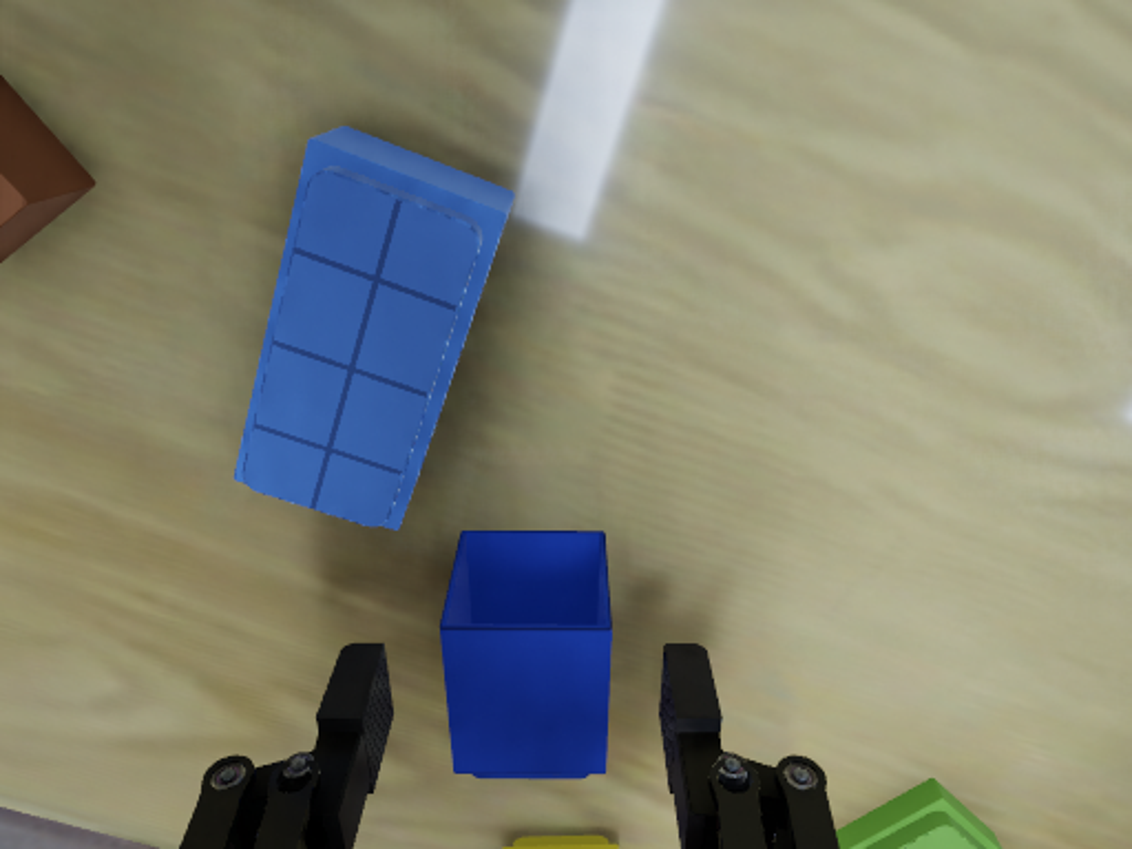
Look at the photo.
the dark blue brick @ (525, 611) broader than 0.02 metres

Yes

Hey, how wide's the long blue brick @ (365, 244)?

Something like 0.032 metres.

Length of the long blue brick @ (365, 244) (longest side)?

Estimated 0.064 metres.

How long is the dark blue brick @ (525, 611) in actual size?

Approximately 0.050 metres.

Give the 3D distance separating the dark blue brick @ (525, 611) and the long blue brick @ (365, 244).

Roughly 0.095 metres in a straight line.

